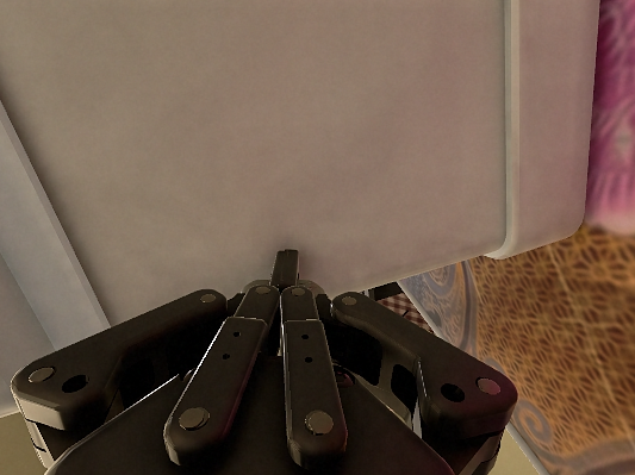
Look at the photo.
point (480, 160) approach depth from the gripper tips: 31 mm
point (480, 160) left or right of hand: Right
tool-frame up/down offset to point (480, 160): 49 mm up
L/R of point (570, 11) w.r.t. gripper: Right
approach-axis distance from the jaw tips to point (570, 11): 38 mm
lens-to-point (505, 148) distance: 180 mm
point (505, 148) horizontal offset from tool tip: 115 mm to the right
